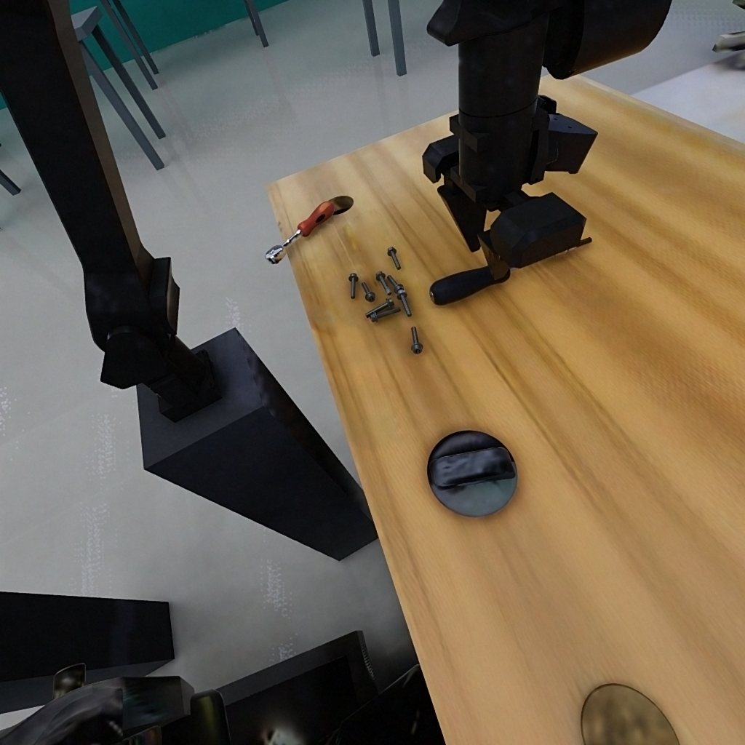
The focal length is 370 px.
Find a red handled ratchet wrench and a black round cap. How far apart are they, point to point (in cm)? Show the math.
Red handled ratchet wrench: pixel (281, 249), depth ~ 52.3 cm
Black round cap: pixel (486, 464), depth ~ 29.3 cm
Difference in the image plane ~ 33.4 cm
Depth difference = 52.3 - 29.3 = 23.0 cm
Straight-line distance = sqrt(difference in the image plane**2 + depth difference**2) = sqrt(33.4**2 + 23.0**2) = 40.6 cm
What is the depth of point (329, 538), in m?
0.822
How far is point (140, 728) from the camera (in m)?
0.396
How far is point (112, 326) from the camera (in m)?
0.300
